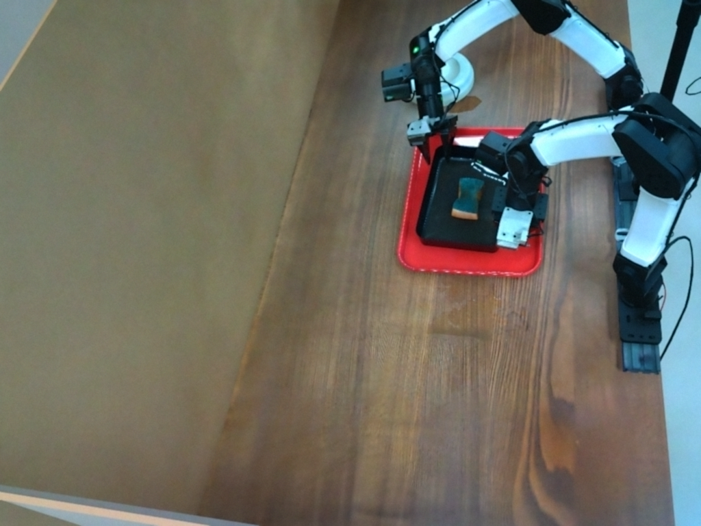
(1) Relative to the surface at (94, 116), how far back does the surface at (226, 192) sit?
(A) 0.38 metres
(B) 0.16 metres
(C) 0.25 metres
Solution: (A) 0.38 metres
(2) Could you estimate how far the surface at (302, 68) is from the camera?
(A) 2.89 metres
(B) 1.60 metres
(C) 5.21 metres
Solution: (B) 1.60 metres
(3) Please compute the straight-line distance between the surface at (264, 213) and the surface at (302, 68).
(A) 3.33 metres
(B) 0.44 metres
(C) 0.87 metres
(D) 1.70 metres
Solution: (B) 0.44 metres
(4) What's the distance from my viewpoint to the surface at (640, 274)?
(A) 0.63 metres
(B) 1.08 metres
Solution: (B) 1.08 metres
